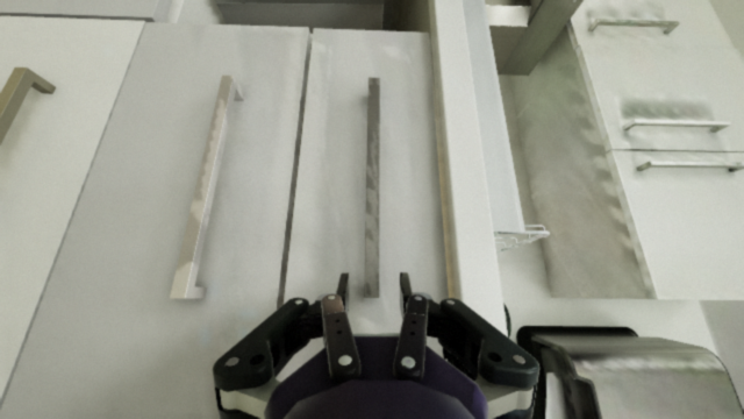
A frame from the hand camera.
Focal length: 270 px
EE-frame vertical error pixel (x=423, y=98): up by 6.6 in
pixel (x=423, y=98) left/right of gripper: right
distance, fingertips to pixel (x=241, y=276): 5.3 in
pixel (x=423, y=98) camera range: 12.8 in
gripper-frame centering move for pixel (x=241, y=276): left by 5.0 in; down by 0.6 in
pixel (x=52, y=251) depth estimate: 10.1 in
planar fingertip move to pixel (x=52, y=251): left by 12.2 in; up by 0.3 in
